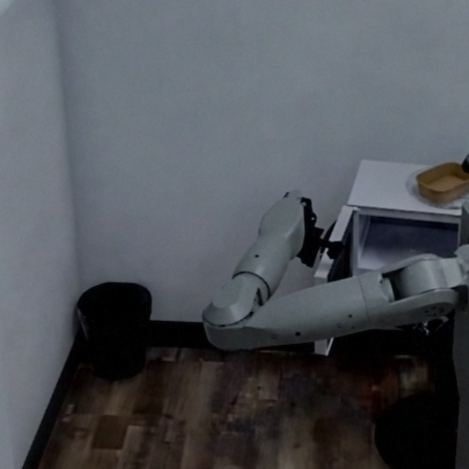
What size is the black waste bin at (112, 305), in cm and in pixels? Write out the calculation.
True span ~ 34.0 cm
Edges: (114, 282), (114, 380)
Span in the image = 380 - 282 = 98 px
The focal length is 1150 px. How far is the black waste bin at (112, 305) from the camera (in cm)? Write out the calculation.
Depth = focal length * true span / span in the image = 1150 * 34.0 / 98 = 399.0 cm
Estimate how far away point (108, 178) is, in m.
3.937
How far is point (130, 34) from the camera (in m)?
3.722
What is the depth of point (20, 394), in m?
3.436
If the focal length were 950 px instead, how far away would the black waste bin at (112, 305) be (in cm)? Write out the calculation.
Depth = focal length * true span / span in the image = 950 * 34.0 / 98 = 329.6 cm
